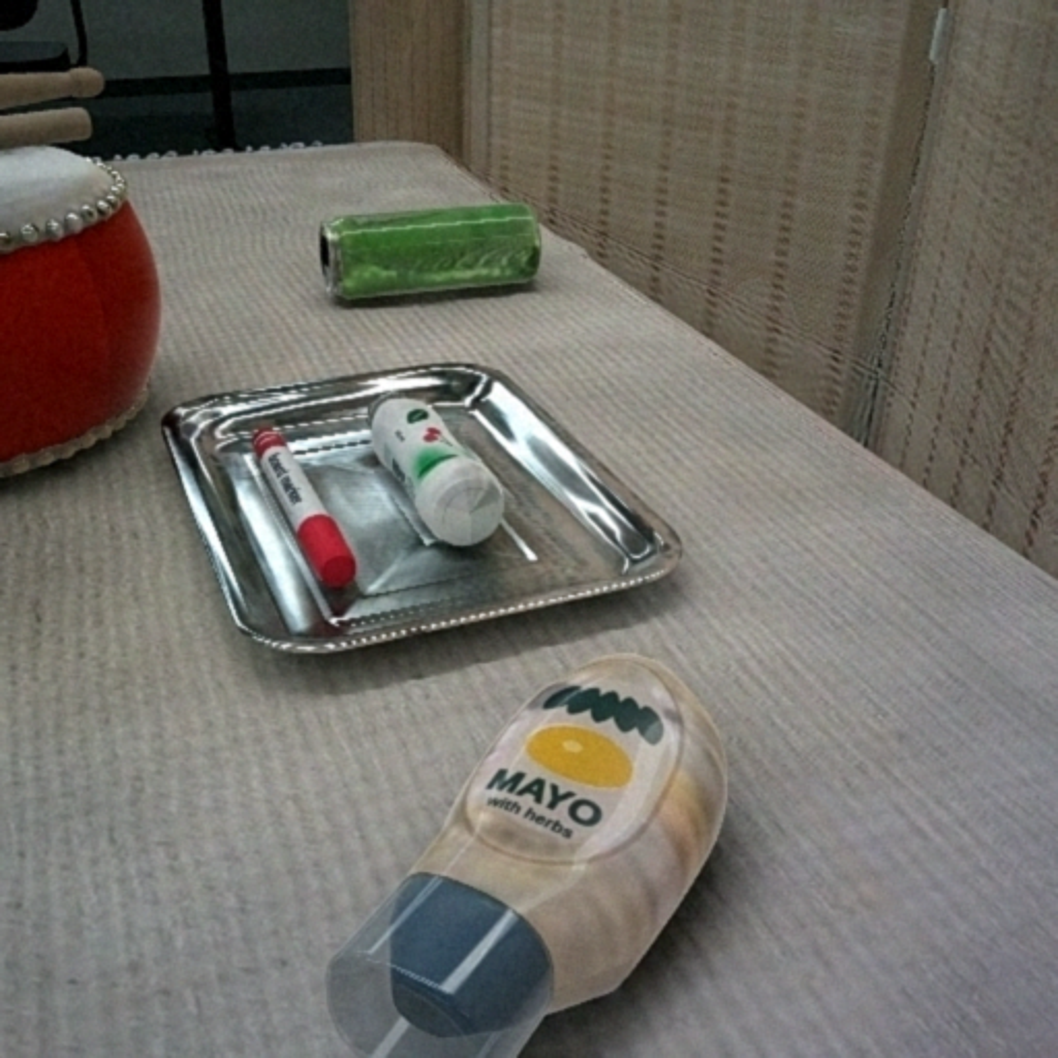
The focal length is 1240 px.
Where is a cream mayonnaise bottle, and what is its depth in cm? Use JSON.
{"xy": [585, 862], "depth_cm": 32.2}
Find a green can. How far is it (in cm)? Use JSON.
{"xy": [447, 251], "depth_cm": 84.2}
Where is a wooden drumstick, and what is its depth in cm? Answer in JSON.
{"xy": [13, 96], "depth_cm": 57.1}
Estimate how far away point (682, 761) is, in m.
0.35
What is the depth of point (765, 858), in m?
0.38
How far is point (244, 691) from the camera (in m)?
0.46
